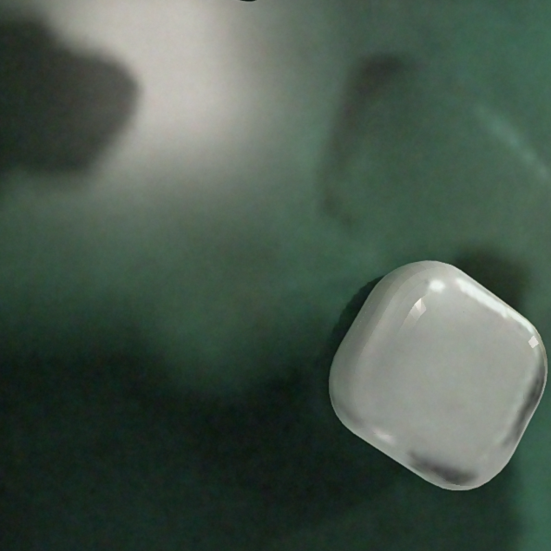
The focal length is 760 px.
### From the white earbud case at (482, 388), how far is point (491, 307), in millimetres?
~20 mm

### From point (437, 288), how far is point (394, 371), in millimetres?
~23 mm

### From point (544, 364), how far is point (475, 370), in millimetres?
~22 mm

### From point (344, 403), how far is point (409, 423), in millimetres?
~16 mm

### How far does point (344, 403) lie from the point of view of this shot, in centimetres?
That's 17.9 cm.

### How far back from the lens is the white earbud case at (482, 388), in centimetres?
The camera is 18.5 cm from the white earbud case at (482, 388).

